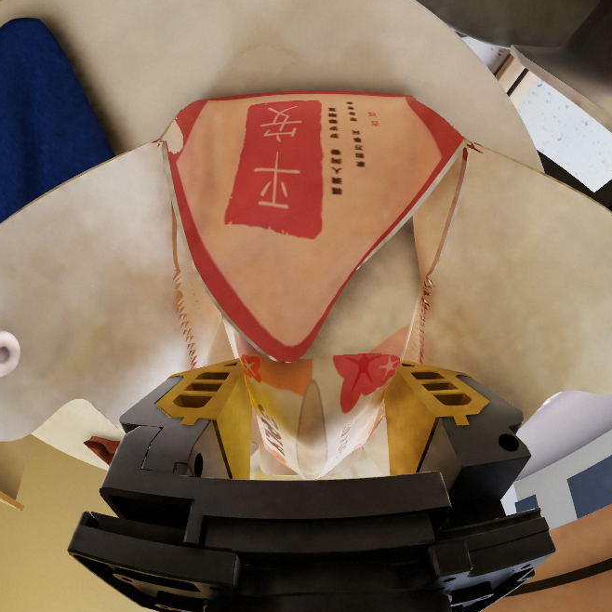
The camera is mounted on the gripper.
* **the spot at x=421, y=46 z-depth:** 10.8 cm
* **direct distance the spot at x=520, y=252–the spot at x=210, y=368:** 10.9 cm
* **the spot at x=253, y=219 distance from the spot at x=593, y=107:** 34.5 cm
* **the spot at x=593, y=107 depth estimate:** 19.8 cm
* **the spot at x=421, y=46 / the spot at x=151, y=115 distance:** 12.2 cm
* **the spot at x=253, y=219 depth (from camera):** 8.9 cm
